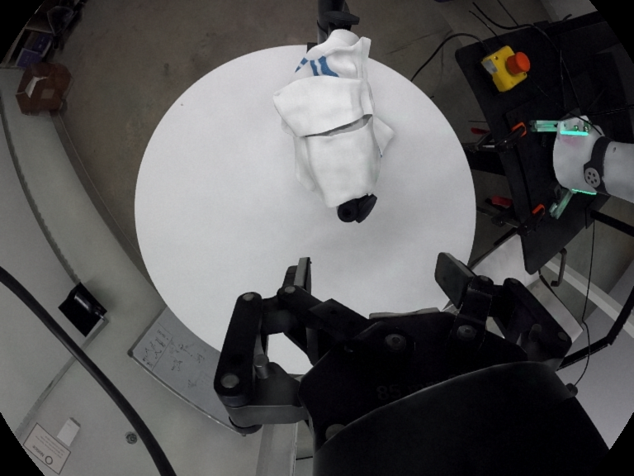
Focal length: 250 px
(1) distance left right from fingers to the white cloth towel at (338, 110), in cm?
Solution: Looks like 1.9 cm to the left.
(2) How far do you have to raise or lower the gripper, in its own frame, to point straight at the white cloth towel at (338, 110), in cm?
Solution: You'd move 11.2 cm up.
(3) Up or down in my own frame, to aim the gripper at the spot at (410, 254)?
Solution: It's down.
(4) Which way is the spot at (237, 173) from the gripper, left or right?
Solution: Left.
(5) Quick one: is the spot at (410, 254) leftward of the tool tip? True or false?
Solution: false
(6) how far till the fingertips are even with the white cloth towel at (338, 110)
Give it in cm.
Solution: Roughly 9.3 cm.
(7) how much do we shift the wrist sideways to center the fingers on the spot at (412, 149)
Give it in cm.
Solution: Looks like 15.9 cm to the right.
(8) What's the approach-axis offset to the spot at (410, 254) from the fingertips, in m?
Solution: 0.371 m from the fingertips.
